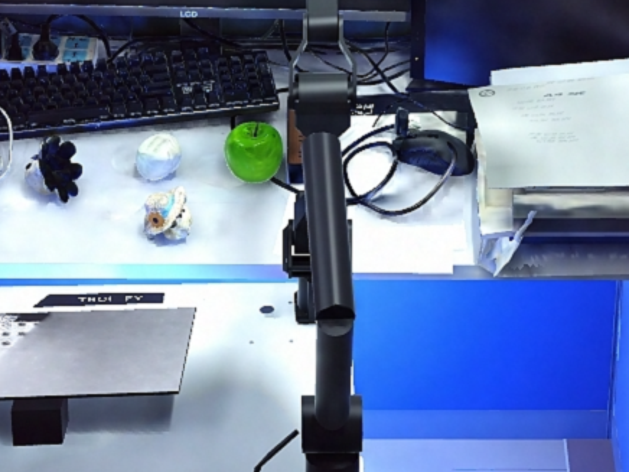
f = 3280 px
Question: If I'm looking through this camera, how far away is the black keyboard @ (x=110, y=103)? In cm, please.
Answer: 464 cm

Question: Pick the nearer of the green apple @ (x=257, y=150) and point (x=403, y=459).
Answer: the green apple @ (x=257, y=150)

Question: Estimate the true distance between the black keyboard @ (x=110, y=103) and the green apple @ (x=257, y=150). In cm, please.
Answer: 27 cm

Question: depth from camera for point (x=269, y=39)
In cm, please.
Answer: 486 cm

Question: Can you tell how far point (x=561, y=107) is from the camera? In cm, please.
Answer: 447 cm

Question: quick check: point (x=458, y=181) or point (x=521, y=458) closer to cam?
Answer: point (x=458, y=181)

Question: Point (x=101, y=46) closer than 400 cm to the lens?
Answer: no

